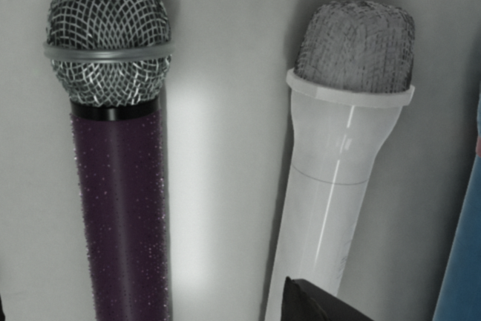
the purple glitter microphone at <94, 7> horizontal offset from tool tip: left by 2.4 centimetres
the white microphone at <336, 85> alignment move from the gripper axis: right by 6.4 centimetres, then up by 3.3 centimetres
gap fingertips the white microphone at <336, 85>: 11.1 centimetres
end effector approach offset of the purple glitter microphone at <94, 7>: 8.2 centimetres
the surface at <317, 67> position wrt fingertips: right by 5.8 centimetres, then up by 3.9 centimetres, then forward by 9.1 centimetres
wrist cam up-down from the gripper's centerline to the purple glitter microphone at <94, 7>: up by 6.1 centimetres
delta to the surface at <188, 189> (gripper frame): right by 0.8 centimetres, then down by 3.0 centimetres, then forward by 13.0 centimetres
